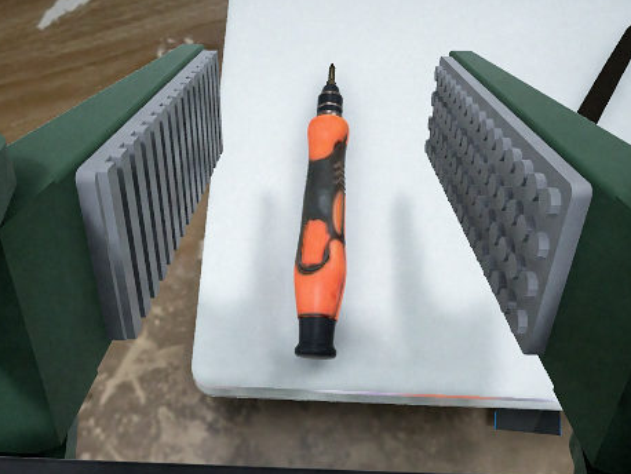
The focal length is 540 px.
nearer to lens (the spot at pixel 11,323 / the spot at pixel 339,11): The spot at pixel 11,323.
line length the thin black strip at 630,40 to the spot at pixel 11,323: 286 millimetres.
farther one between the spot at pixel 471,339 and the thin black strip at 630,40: The thin black strip at 630,40.
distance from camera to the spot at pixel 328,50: 252 millimetres.
